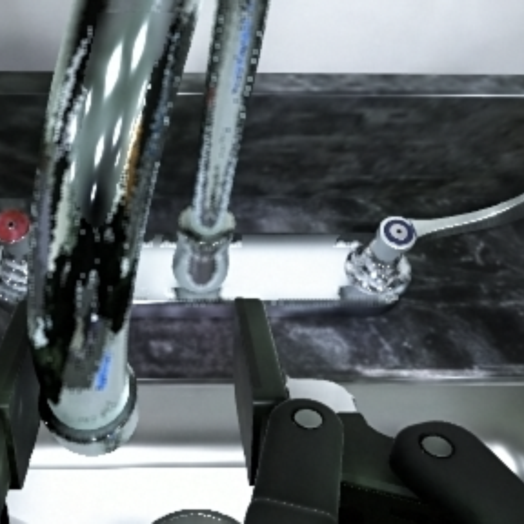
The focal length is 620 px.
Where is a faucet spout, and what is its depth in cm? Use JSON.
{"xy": [95, 159], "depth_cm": 8.3}
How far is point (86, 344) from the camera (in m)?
0.099
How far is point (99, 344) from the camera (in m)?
0.100
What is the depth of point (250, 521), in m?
0.078
